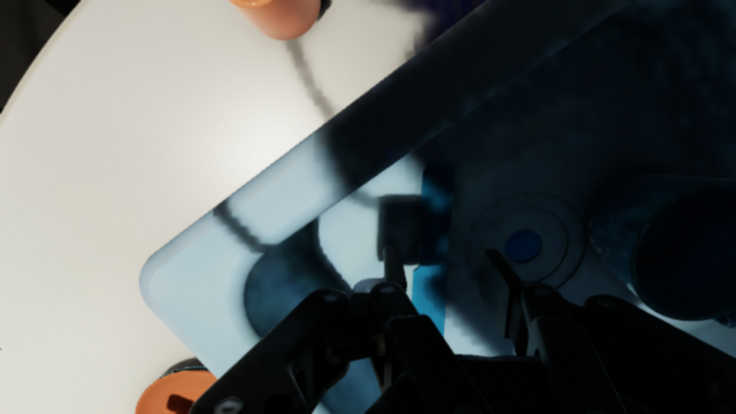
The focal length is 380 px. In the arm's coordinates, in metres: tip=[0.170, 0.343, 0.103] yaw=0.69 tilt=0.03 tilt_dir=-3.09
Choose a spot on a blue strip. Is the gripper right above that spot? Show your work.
Blue strip: pixel (431, 192)
Going straight down, the gripper lands at: (433, 252)
Gap right in the image ≈ -0.002 m
Gap up in the image ≈ 0.030 m
Image right, in the arm's axes = (cos(yaw), sin(yaw)) = (cos(0.69), sin(0.69)) = (0.771, 0.637)
Image up, in the arm's axes = (-sin(yaw), cos(yaw)) = (-0.637, 0.771)
Move = gap right · image right + gap up · image up = -0.002 · (0.771, 0.637) + 0.030 · (-0.637, 0.771) = (-0.021, 0.022) m
Target = tip + move = (0.170, 0.343) + (-0.021, 0.022) = (0.149, 0.365) m
Length of the move = √((-0.021)² + 0.022²) = 0.030 m
Lined up (within 0.02 m)? 0.030 ≥ 0.02, so no
